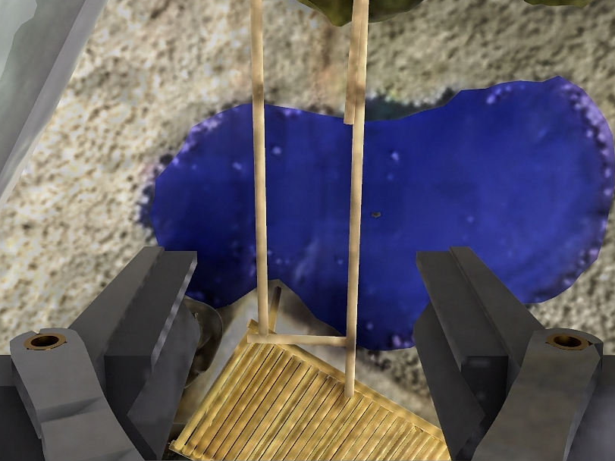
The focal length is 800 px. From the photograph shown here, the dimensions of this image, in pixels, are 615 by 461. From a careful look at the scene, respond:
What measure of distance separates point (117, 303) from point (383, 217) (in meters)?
0.155

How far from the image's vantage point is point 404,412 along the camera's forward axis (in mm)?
260

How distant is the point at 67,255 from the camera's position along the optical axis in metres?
0.283

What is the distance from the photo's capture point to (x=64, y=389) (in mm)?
104

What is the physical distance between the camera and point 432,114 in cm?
27.4

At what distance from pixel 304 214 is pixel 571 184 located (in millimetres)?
95

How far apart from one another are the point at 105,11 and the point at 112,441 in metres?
0.185

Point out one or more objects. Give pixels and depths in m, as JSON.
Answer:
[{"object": "tan stick", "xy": [359, 95], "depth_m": 0.212}]

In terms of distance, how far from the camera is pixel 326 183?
28.4 cm

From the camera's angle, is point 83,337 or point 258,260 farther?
point 258,260

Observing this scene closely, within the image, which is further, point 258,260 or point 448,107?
point 448,107

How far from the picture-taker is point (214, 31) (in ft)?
0.839

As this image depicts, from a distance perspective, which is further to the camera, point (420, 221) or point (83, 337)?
point (420, 221)

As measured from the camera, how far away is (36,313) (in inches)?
11.17

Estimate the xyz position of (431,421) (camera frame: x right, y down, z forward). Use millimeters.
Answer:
(46, 71, 299)

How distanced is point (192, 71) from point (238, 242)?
0.066 metres

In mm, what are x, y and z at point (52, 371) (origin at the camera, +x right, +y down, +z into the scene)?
(-35, 19, 109)

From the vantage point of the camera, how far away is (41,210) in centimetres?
27.5
